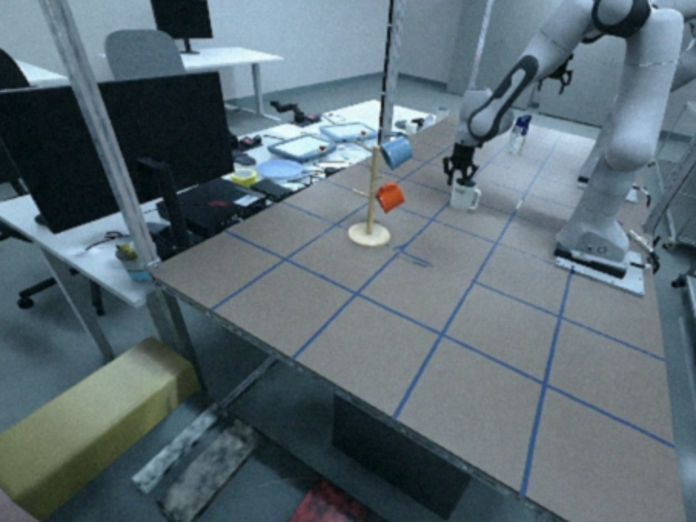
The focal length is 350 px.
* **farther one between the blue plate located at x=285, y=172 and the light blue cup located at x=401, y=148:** the blue plate
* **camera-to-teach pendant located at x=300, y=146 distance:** 183.5 cm
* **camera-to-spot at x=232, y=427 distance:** 102.0 cm
